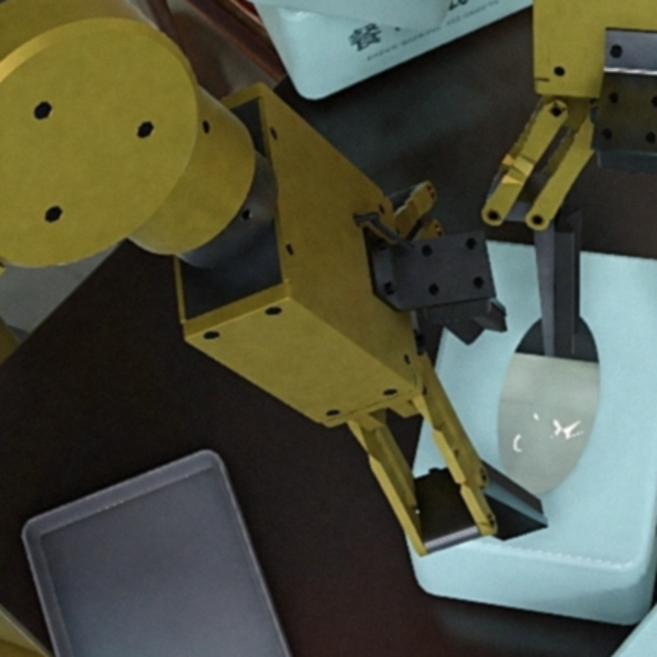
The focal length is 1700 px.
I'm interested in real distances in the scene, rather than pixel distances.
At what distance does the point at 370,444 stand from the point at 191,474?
25.0cm

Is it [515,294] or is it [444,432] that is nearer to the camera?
[444,432]

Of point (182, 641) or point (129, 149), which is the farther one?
point (182, 641)

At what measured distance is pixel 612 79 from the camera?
24.97 inches

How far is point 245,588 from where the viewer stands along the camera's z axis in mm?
827

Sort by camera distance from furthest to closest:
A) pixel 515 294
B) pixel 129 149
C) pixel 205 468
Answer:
pixel 205 468, pixel 515 294, pixel 129 149

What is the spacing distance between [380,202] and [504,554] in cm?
19.1

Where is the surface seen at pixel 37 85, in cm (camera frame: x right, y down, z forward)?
(-6.0, -5.0, 35.9)

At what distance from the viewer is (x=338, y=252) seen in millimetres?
572

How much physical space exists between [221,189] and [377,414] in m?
0.139

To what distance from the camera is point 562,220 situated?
0.711 metres

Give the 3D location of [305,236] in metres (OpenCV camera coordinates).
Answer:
(-0.007, -0.029, 0.551)

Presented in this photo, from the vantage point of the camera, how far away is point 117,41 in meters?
0.364

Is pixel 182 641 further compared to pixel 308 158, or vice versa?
pixel 182 641

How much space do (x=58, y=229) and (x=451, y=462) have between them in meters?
0.265

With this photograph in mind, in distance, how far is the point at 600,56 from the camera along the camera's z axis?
63.6 cm

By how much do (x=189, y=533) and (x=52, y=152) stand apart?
1.619ft

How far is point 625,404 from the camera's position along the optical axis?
0.753 m

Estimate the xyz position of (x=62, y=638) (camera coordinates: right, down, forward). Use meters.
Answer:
(-0.129, 0.151, 0.831)

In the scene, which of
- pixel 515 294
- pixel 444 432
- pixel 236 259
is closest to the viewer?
pixel 236 259

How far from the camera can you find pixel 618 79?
0.634 m

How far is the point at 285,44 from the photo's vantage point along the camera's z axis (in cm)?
90.9
